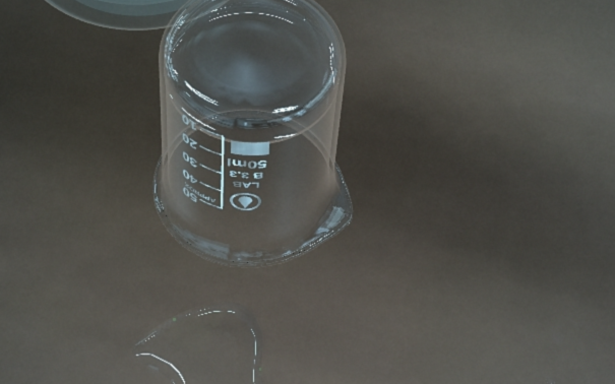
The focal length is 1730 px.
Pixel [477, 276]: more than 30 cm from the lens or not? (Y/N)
Y

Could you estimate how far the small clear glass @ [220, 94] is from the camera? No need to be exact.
39 cm

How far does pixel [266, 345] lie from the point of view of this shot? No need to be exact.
42 cm

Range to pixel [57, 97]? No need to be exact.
46 cm

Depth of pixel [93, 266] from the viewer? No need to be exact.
43 cm

